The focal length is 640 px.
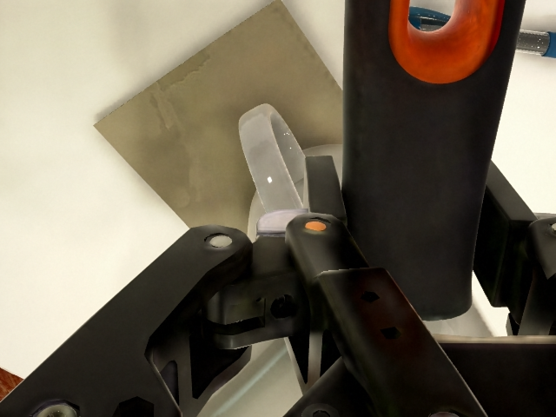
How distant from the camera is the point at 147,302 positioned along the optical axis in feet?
0.330

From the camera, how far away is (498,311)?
37.3 cm

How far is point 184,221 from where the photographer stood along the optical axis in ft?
1.120

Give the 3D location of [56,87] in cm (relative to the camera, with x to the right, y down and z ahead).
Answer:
(-10.7, -5.8, 30.9)

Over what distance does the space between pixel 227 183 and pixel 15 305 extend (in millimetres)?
146

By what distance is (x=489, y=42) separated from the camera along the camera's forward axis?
127 millimetres

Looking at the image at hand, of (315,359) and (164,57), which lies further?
(164,57)

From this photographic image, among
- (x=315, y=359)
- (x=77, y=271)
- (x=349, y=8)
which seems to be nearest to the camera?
(x=315, y=359)

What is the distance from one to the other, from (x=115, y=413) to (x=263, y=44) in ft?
0.788

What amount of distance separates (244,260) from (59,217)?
0.251 meters

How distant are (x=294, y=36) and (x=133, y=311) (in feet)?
0.725

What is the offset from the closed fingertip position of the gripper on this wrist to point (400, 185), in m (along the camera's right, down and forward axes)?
(-0.004, 0.000, -0.033)

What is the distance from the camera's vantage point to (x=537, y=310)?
0.376ft

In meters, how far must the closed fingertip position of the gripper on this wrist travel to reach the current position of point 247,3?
0.157

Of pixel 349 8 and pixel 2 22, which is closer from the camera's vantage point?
pixel 349 8

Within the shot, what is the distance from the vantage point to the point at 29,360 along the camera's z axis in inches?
15.19

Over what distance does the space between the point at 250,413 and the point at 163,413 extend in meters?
0.094

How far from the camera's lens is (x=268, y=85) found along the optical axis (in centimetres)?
30.7

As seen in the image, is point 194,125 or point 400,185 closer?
point 400,185

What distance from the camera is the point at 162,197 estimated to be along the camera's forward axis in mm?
334

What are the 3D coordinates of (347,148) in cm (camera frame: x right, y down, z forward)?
(1.5, -1.3, 14.2)

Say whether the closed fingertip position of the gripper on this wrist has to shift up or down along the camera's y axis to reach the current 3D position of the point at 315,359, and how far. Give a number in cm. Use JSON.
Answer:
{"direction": "down", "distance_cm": 3.0}

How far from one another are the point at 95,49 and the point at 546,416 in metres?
0.269

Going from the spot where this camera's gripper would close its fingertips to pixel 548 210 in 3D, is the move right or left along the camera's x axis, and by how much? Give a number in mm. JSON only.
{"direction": "right", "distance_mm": 114}

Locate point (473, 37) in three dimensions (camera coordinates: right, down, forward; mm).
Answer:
(39, -34, 129)

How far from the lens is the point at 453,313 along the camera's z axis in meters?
0.151

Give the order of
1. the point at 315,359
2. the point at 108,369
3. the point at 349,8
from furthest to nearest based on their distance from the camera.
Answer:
1. the point at 349,8
2. the point at 315,359
3. the point at 108,369
